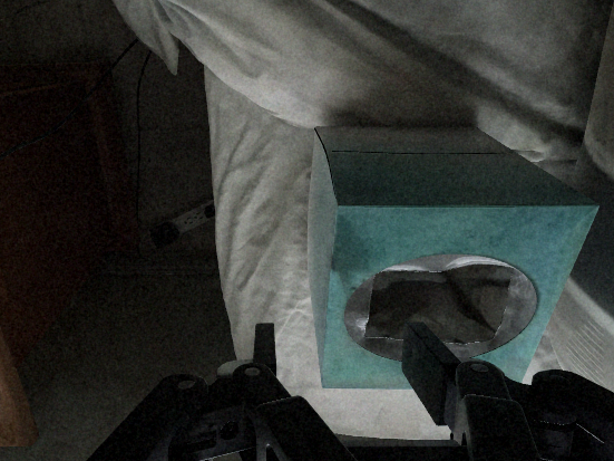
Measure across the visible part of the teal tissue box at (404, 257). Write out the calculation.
Real size ~ 13.9 cm
Edge pixels: (307, 257), (577, 257)
Size in pixels = 577 - 307 = 270 px
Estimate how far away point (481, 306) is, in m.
0.27
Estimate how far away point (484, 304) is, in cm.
26.8
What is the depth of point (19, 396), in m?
0.48
